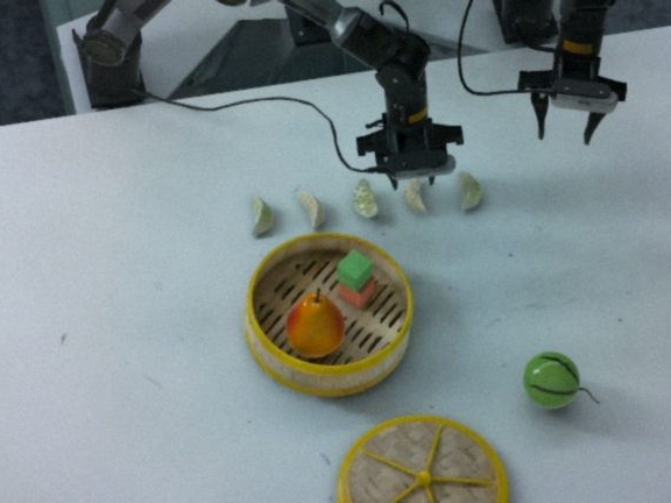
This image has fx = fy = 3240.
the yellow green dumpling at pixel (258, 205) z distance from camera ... 4.41 m.
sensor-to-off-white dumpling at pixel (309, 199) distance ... 4.42 m.
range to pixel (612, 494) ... 4.22 m.
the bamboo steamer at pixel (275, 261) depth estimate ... 4.34 m.
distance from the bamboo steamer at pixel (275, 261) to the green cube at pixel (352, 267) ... 0.12 m.
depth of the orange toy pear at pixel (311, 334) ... 4.23 m.
